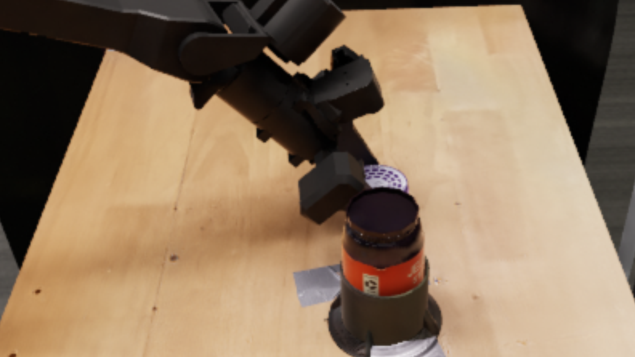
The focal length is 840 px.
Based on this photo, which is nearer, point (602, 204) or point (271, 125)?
point (271, 125)

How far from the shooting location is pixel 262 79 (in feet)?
2.445

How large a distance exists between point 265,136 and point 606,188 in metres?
1.680

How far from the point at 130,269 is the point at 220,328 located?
12.8 centimetres

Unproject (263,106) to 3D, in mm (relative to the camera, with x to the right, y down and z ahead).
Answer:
(-47, -63, 754)

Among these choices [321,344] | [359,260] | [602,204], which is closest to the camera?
[359,260]

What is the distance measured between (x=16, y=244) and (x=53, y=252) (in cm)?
67.6

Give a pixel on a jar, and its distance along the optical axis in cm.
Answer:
(377, 247), 67.7 cm

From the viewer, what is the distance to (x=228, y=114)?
3.477 ft

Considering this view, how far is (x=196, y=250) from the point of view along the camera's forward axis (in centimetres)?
86.5

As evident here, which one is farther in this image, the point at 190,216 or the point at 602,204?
the point at 602,204

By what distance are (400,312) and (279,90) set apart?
222mm

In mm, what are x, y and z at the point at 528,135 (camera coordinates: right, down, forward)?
(249, -51, 988)

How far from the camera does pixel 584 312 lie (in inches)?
29.99

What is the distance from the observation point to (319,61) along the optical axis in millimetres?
1149

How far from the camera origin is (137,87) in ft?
3.684

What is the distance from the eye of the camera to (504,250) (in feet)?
2.740

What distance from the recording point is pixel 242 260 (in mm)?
850
